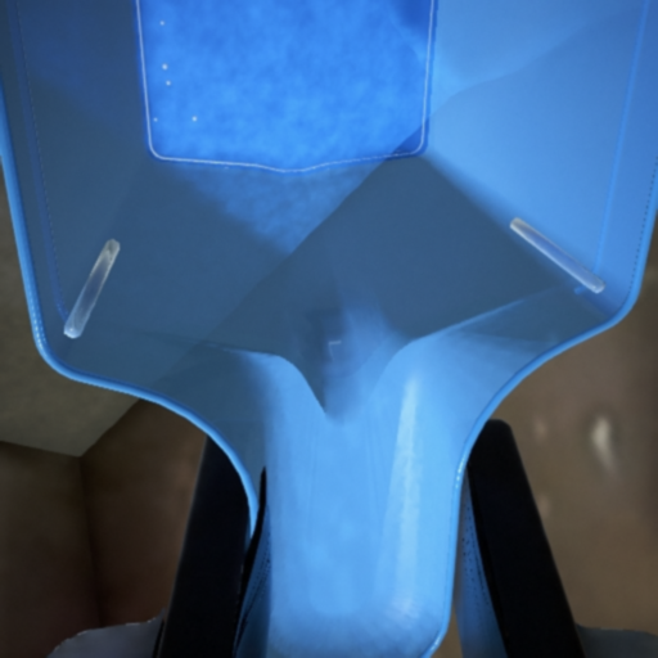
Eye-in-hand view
Which lies at a shorter distance from the camera: the point at (202, 492) or the point at (44, 404)?
[1] the point at (44, 404)
[2] the point at (202, 492)
2
From where this photo was taken, how far away is the point at (590, 446)?
[1] 3.2 inches
[2] 4.8 inches
2
In three-dimensional space, how far apart are the point at (202, 492) and the point at (44, 404)?
[1] 5.5 inches
[2] 0.6 inches
[3] 2.6 inches
[4] 1.2 inches
1
